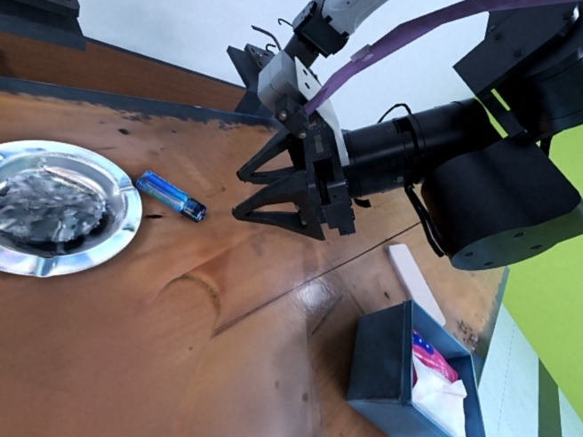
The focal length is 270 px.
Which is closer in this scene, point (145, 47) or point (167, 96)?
point (167, 96)

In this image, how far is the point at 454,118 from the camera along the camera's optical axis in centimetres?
19.4

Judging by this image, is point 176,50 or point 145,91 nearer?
point 145,91

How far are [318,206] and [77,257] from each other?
183mm

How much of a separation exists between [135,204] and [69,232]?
0.052 meters

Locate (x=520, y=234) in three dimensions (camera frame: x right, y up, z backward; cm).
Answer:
(12.3, -0.8, -14.8)

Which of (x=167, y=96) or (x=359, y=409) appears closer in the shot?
(x=359, y=409)

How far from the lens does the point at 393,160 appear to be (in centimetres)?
20.3

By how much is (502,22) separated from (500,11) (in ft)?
0.034

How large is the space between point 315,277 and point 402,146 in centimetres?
21.7

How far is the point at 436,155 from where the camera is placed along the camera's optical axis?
0.198 m

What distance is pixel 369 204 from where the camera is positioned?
24.6 centimetres

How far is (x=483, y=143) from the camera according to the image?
192 millimetres

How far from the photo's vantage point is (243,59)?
52.1 cm

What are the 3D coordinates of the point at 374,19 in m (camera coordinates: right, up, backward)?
(0.374, 0.904, -1.216)

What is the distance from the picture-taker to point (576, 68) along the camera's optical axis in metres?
0.147

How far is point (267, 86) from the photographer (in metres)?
0.170
